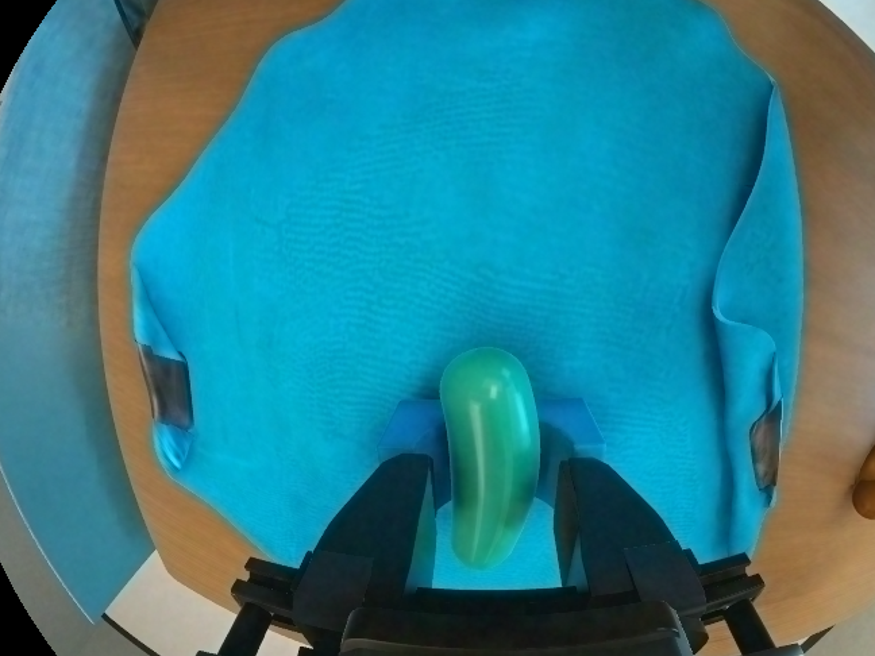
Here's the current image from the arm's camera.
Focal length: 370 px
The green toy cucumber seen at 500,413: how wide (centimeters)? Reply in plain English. Side to side, the width of the green toy cucumber seen at 500,413 is about 2.3 centimetres.
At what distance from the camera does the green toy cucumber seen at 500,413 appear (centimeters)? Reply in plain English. Along the camera's viewing axis, the green toy cucumber seen at 500,413 is 8.1 centimetres out.
